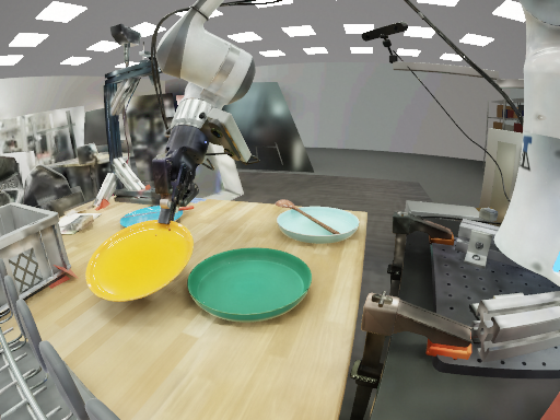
the camera and the yellow plate located at (x=125, y=266) more than 0.15 m apart?
Yes.
the camera and the brown spoon located at (x=290, y=203) more than 0.4 m apart?
Yes.
the camera and the green plate located at (x=263, y=279) more than 0.3 m apart?
Yes.
the camera and the surface at (x=318, y=268) more than 1.1 m apart?
No.
the camera and the surface at (x=393, y=26) more than 0.32 m apart?
Yes.
